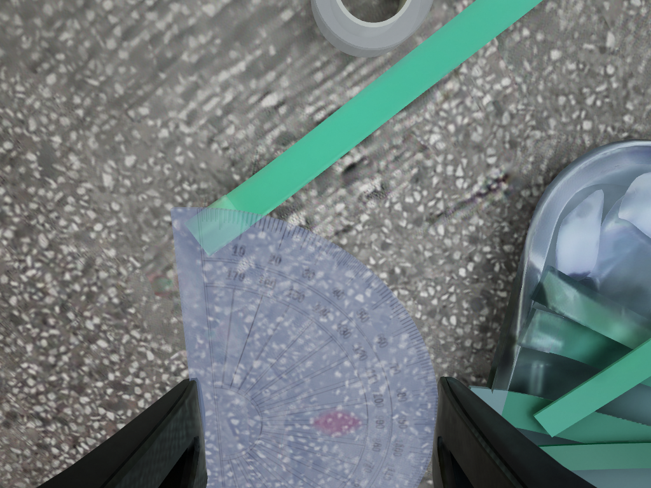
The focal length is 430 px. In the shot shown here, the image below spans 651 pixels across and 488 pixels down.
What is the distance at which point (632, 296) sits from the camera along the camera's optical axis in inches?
7.32

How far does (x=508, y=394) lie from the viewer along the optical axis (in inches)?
7.29

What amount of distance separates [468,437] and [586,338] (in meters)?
0.15

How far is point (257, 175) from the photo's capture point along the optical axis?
0.544 ft

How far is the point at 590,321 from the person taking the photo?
7.14 inches

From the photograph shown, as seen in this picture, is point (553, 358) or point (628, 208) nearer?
point (628, 208)

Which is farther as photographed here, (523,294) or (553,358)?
(553,358)

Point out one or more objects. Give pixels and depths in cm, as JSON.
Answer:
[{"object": "light green strip", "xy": [393, 84], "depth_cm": 16.5}, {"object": "strip offcut", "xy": [574, 303], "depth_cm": 17.8}, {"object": "tape roll", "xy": [342, 36], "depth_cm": 14.4}]

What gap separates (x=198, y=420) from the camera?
0.299ft

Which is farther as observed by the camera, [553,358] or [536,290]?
[553,358]

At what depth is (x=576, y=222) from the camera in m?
0.17

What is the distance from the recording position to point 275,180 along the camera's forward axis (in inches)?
6.55

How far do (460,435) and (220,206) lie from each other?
0.388ft

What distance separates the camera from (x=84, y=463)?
62 mm

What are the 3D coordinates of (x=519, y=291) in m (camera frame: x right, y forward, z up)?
(0.077, 0.170, -0.019)

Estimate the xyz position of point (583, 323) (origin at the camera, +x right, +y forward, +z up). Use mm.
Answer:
(108, 181, -33)
